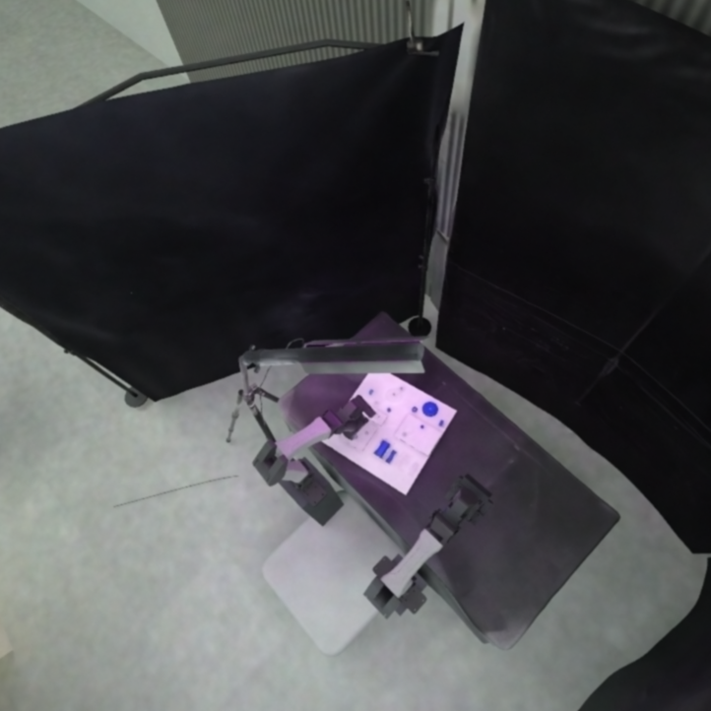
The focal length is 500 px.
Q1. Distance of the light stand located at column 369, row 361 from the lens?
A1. 1.30 metres

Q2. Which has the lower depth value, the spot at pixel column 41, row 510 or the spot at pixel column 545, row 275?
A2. the spot at pixel column 545, row 275

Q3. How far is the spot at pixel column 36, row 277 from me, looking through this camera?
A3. 1.98 metres

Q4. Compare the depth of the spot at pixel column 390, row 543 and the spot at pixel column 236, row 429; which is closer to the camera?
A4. the spot at pixel column 390, row 543

